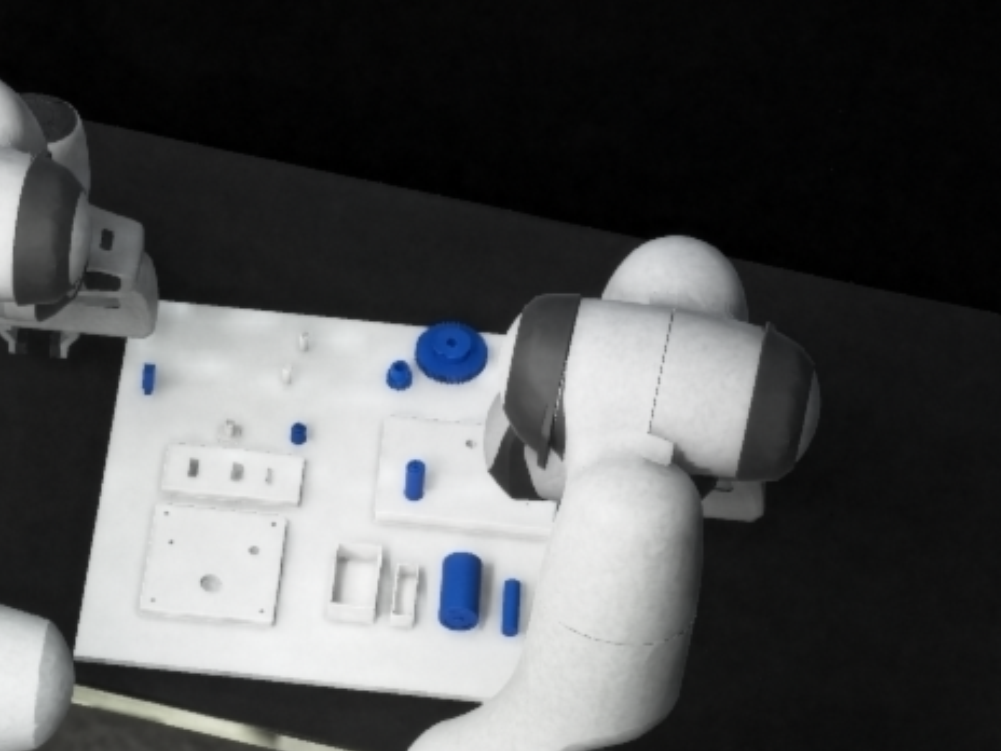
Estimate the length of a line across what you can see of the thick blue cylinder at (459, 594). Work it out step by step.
Actual size ≈ 6.5 cm
Edges: (457, 629), (463, 552)
Size in the image = √((463 - 457)² + (629 - 552)²) = 77 px
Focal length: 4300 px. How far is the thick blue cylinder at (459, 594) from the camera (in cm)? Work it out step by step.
Distance from the camera = focal length · actual size / size in the image = 4300 · 6.5 / 77 = 363.0 cm
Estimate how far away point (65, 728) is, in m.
4.44
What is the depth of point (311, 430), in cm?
367.1
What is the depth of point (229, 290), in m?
3.78
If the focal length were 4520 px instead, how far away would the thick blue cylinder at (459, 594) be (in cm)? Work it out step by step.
Distance from the camera = focal length · actual size / size in the image = 4520 · 6.5 / 77 = 381.6 cm
